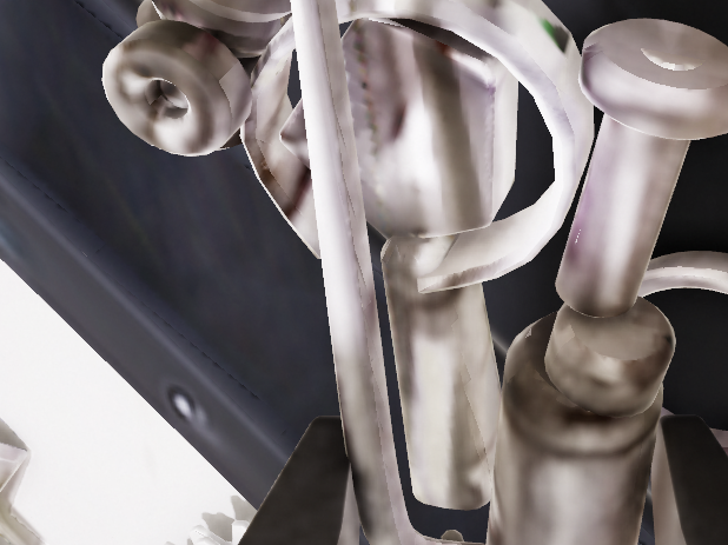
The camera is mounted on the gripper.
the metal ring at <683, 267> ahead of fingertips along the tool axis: 4 cm
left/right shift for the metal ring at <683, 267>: Right: 3 cm
